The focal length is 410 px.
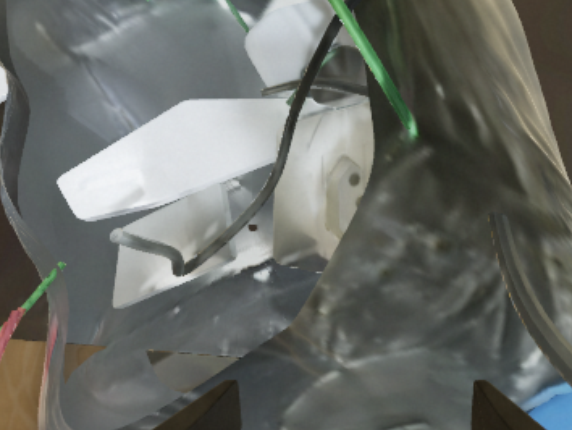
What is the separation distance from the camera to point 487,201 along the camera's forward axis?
79 millimetres

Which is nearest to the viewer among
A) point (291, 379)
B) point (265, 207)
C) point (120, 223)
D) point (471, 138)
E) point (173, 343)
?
point (471, 138)

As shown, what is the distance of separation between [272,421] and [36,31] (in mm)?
227

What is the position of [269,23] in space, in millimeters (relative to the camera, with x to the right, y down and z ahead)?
(-5, -85, 178)

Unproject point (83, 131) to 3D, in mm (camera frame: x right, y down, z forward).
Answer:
(-117, -53, 279)

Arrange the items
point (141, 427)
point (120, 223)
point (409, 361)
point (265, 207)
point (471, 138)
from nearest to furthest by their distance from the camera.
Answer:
point (471, 138), point (409, 361), point (141, 427), point (265, 207), point (120, 223)

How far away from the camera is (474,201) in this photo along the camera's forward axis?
0.08 meters

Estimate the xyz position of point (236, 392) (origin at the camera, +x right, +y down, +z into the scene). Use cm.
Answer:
(-0.9, 3.9, 10.0)

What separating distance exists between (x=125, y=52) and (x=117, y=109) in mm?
48

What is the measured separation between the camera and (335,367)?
124mm

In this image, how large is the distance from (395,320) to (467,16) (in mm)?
74

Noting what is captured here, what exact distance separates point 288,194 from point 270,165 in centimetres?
7.5

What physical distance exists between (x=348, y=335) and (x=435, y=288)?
0.03 metres

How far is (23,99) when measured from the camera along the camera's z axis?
25.3 centimetres

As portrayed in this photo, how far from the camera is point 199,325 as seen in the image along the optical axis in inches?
8.25

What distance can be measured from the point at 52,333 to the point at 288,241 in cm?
11.8

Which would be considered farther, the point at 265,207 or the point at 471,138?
the point at 265,207

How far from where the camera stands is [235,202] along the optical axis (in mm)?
242

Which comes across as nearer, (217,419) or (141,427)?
(217,419)

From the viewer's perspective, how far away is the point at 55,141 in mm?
262

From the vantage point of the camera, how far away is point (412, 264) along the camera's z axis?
9.6 cm

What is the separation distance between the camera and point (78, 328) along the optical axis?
0.745 ft

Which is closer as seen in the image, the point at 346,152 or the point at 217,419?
the point at 217,419
